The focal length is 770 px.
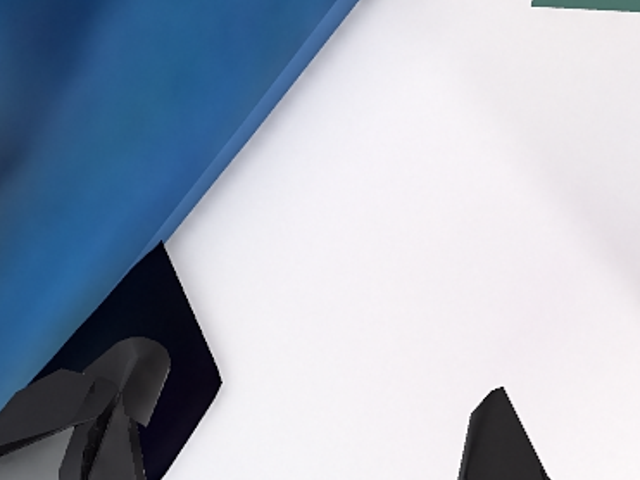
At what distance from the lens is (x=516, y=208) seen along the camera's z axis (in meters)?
0.33

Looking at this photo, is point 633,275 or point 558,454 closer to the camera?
point 558,454

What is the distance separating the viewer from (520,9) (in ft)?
1.22

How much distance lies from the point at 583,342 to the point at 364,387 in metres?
0.09

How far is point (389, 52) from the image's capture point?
0.36 meters

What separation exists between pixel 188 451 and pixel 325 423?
54 millimetres

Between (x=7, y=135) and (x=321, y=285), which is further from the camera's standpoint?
(x=321, y=285)

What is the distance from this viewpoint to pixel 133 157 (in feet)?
0.99

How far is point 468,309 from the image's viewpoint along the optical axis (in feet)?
1.03

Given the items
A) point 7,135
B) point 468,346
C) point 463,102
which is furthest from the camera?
point 463,102

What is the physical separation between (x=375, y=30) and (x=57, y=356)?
0.21 metres

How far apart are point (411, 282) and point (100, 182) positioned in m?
0.13

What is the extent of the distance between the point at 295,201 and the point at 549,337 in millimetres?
118

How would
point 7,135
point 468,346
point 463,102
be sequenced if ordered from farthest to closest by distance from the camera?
1. point 463,102
2. point 468,346
3. point 7,135

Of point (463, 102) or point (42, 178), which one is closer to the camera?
point (42, 178)

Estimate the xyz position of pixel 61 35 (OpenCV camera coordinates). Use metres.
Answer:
(-0.098, -0.077, 0.291)

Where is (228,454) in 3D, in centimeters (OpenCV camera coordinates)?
(-3.5, 8.3, 29.4)

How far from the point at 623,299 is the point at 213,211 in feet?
0.57

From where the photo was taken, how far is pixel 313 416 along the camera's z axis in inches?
11.74

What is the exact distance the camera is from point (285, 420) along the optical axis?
0.978ft

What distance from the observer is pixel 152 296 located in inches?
12.18

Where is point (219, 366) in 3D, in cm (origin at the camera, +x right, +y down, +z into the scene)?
(-4.0, 5.1, 30.8)

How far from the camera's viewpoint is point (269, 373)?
0.31m
